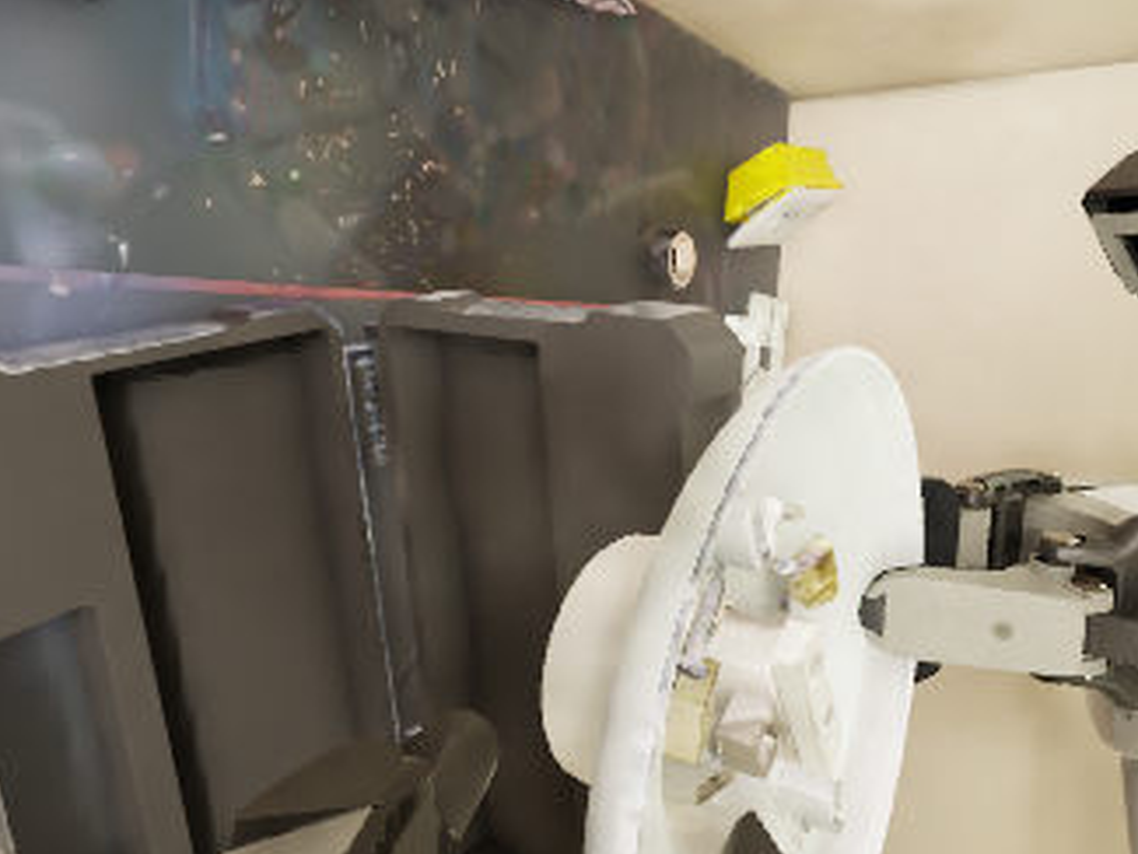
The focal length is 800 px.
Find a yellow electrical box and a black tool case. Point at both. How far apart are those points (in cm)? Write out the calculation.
Yellow electrical box: at (796, 197), depth ≈ 68.9 cm
Black tool case: at (232, 474), depth ≈ 35.2 cm
Difference in the image plane ≈ 38.8 cm
Depth difference = 68.9 - 35.2 = 33.7 cm
Distance = sqrt(difference in the image plane^2 + depth difference^2) = sqrt(38.8^2 + 33.7^2) = 51.4 cm
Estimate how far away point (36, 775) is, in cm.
30.2
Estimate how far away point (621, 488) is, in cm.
27.6
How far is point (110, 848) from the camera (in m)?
0.33
